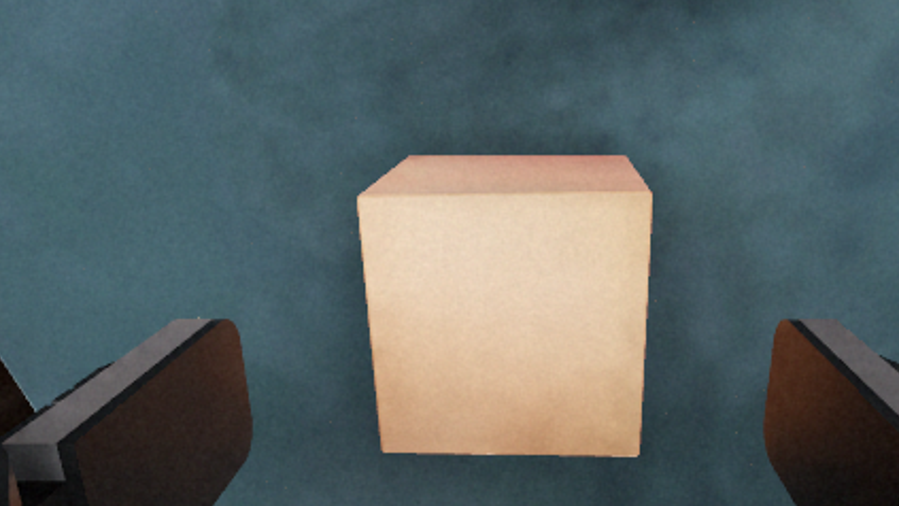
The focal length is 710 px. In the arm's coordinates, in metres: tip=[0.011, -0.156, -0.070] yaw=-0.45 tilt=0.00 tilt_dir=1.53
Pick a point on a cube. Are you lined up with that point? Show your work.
Cube: pixel (511, 311)
Going straight down, the gripper lands at: (512, 321)
Error right in the picture ≈ 0.000 m
Error up in the picture ≈ 0.001 m
Picture right, in the arm's axes = (cos(yaw), sin(yaw)) = (cos(-0.45), sin(-0.45)) = (0.900, -0.435)
Picture up, in the arm's axes = (-sin(yaw), cos(yaw)) = (0.435, 0.900)
Move = error right * picture right + error up * picture up = 0.000 * (0.900, -0.435) + 0.001 * (0.435, 0.900) = (0.000, 0.001) m
New position = tip + move = (0.011, -0.156) + (0.000, 0.001) = (0.011, -0.155) m
Distance to move = sqrt(0.000^2 + 0.001^2) = 0.001 m
Lined up (within 0.02 m)? 0.001 < 0.02, so yes
